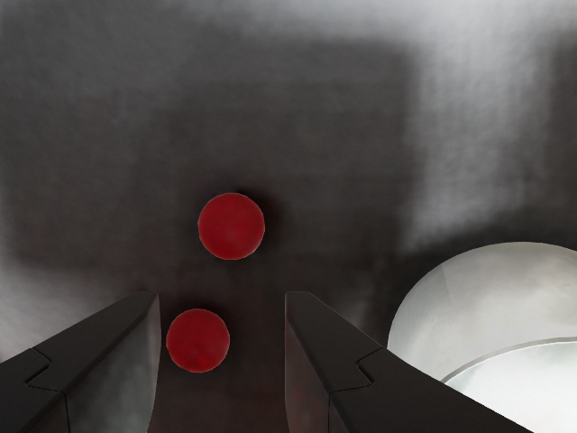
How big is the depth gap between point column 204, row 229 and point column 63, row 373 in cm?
7.3 centimeters.
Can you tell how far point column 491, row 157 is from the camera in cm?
20.7 centimeters.
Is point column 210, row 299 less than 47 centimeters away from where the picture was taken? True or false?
True.
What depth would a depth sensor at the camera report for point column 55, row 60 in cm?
19.8 centimeters.
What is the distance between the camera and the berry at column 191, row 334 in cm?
21.3 centimeters.
